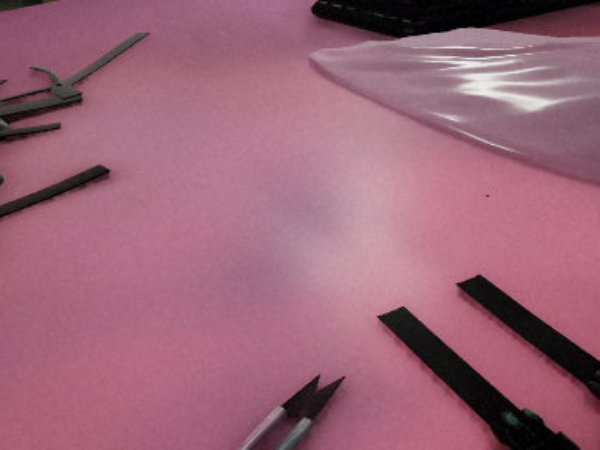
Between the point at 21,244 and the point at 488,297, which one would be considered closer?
the point at 488,297

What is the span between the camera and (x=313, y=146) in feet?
1.907

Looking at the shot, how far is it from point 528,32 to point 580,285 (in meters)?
0.502

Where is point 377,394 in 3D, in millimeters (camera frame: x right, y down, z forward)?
(36, 79, 321)

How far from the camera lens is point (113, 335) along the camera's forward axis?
1.247ft

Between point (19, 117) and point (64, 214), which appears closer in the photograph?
point (64, 214)

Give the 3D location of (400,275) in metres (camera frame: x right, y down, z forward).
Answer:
(0.059, 0.030, 0.402)

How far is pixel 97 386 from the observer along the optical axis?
344mm

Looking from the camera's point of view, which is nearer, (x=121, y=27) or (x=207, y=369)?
(x=207, y=369)

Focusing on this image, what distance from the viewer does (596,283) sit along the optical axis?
1.239 ft

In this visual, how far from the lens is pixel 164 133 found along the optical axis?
2.122 ft

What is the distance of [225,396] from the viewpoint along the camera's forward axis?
0.329 metres

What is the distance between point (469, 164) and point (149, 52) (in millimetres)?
557

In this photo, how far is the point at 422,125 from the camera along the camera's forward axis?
1.946 feet

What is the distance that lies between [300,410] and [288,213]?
0.644 feet

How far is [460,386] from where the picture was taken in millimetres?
316

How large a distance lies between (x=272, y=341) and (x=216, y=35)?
2.272 ft
